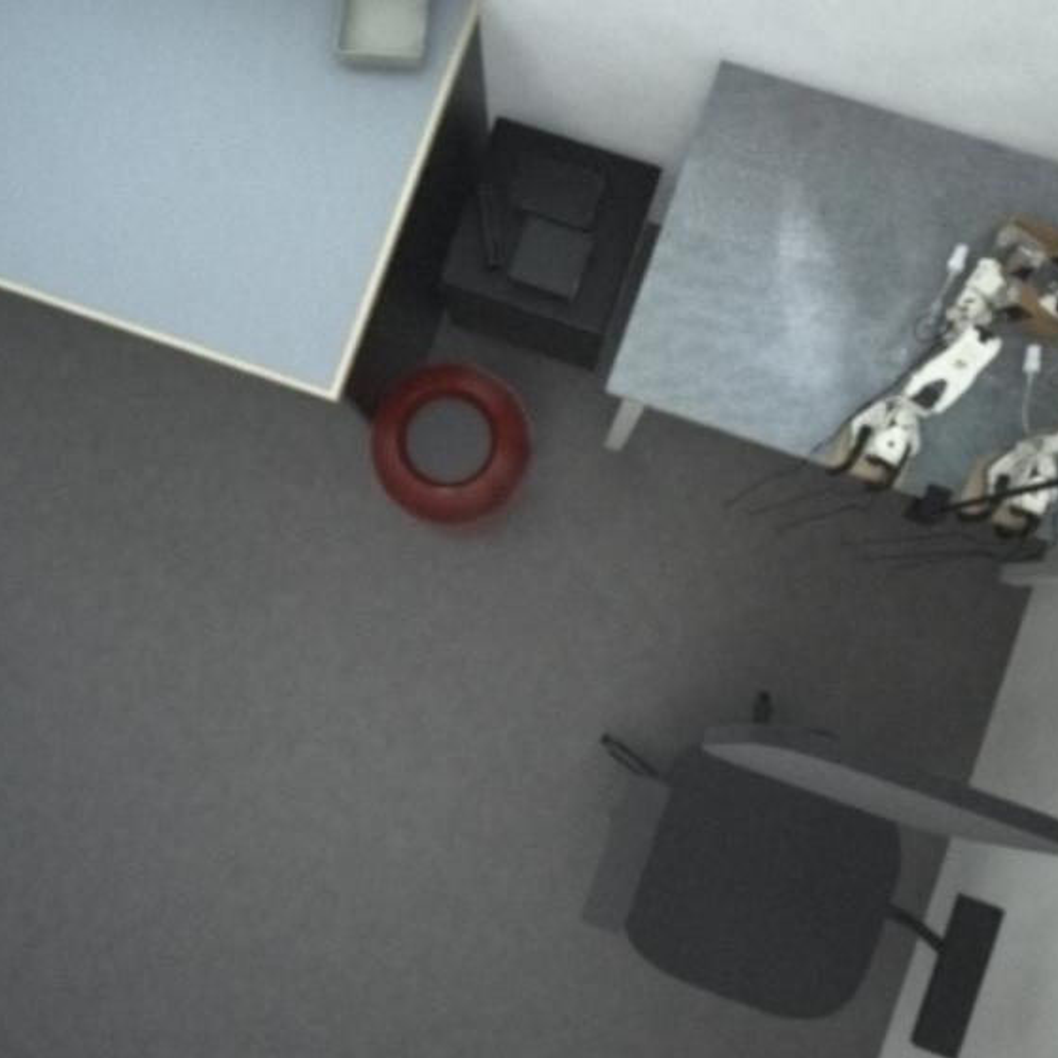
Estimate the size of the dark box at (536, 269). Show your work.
Physical size: about 47.5 cm
Edges: (511, 344), (579, 141)
Apparent size = sqrt((579 - 511)^2 + (344 - 141)^2) = 214 px
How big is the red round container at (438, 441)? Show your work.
Physical size: about 31.8 cm
Edges: (369, 452), (531, 452)
Apparent size = 531 - 369 = 162 px
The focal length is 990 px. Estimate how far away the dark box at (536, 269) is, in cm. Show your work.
Distance = focal length * physical size / apparent size = 990 * 47.5 / 214 = 219.7 cm
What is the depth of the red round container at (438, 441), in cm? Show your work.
Distance = focal length * physical size / apparent size = 990 * 31.8 / 162 = 194.3 cm
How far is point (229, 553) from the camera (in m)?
2.45
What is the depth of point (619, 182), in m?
2.12
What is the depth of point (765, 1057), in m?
2.30
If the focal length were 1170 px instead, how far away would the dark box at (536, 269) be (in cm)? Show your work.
Distance = focal length * physical size / apparent size = 1170 * 47.5 / 214 = 259.7 cm
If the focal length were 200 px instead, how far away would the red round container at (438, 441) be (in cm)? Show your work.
Distance = focal length * physical size / apparent size = 200 * 31.8 / 162 = 39.3 cm
